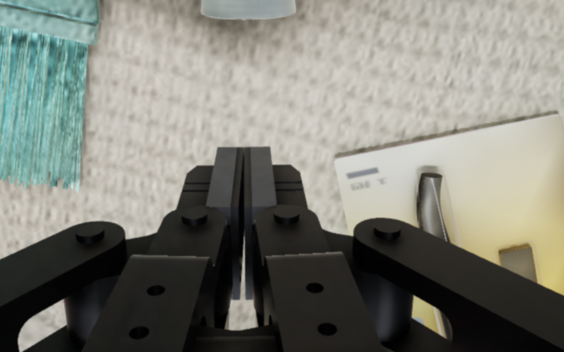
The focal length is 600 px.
### Guess how far pixel (499, 60) is from the lens.
8.9 inches

### From where the camera is, is pixel (118, 290) the more distant one compared to pixel (491, 158)?
nope

### what is distance between pixel (151, 285) and pixel (280, 57)
5.8 inches

### Find the depth of pixel (151, 285).
3.4 inches

### How far is pixel (293, 149) away from pixel (482, 63)?
3.1 inches

### What distance separates pixel (293, 149) from the camera?
9.3 inches

### At what distance from the camera does pixel (280, 57) appear?
8.7 inches

